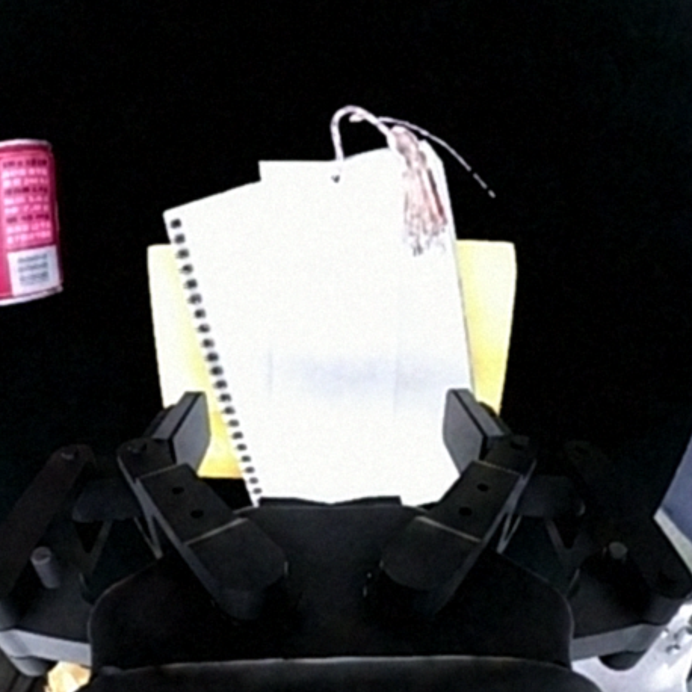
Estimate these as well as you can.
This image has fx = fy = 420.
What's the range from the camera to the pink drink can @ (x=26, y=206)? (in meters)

0.164 m

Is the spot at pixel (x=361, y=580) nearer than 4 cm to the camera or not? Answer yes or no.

no

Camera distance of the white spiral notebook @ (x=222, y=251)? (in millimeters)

205 mm

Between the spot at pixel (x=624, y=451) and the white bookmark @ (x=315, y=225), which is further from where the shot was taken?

the spot at pixel (x=624, y=451)

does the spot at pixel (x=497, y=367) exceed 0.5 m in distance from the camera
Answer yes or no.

no

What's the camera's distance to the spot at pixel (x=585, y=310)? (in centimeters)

24.6 cm

